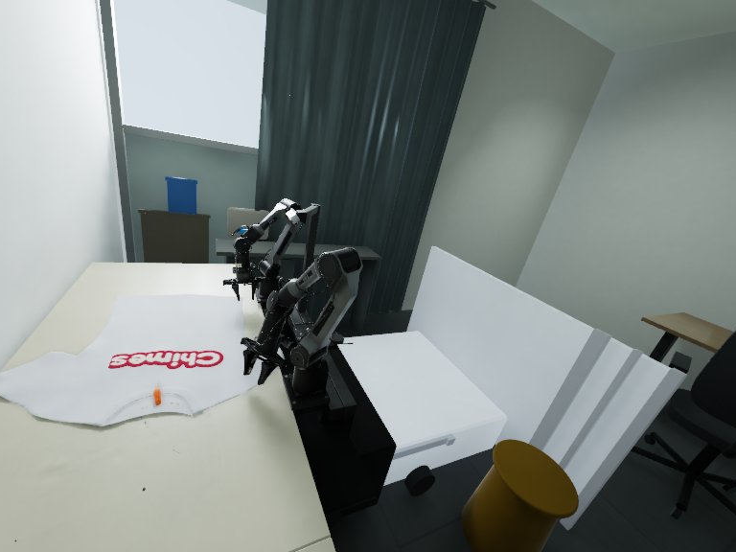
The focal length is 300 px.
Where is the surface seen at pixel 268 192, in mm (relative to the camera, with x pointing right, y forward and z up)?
(-738, 2072, 610)

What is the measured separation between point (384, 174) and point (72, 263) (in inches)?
78.17

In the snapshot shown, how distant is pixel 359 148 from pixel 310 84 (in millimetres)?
519

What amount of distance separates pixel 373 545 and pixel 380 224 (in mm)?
2066

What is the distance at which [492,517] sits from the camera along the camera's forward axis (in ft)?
4.001

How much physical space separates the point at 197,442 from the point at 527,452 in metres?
1.278

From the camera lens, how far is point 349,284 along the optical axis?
26.48 inches

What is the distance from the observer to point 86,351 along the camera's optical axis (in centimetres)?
80.6

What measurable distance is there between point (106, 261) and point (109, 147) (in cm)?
63.7

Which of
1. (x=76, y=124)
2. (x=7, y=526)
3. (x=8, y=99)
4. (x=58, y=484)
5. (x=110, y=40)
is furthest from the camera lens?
(x=110, y=40)

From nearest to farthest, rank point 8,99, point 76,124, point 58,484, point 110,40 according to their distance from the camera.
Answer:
point 58,484, point 8,99, point 76,124, point 110,40

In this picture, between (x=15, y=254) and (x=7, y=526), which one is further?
(x=15, y=254)

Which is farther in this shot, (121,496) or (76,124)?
(76,124)

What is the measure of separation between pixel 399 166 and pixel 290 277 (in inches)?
48.90

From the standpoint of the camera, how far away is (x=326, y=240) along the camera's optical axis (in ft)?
7.920

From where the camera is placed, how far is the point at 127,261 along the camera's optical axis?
6.102 ft

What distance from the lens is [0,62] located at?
0.696m

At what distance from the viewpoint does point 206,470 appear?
61.1cm

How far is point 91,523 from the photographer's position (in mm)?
484

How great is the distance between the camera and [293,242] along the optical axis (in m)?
2.226

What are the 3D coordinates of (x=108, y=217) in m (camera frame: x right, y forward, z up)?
(-1.442, 1.515, 0.330)

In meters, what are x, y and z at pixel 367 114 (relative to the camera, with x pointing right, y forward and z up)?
(-0.032, 2.115, 1.161)
